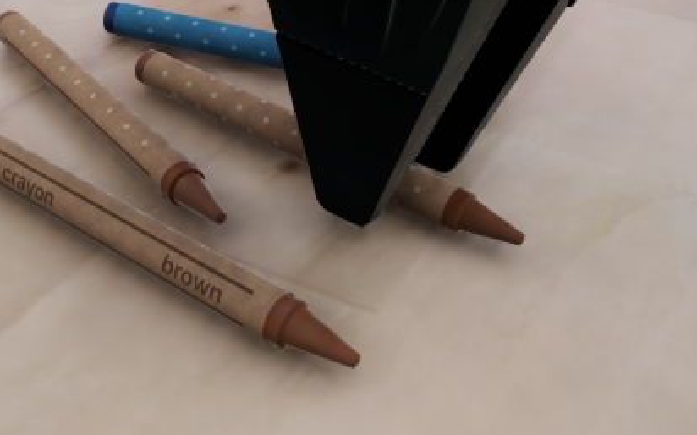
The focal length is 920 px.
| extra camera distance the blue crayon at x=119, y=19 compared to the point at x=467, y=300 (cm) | 6.5 |
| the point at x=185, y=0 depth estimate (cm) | 24.6 |
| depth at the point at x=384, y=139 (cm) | 14.2 |
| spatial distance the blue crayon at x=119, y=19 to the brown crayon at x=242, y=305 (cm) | 11.0 |
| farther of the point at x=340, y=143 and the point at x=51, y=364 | point at x=340, y=143 |
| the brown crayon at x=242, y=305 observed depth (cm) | 13.2 |
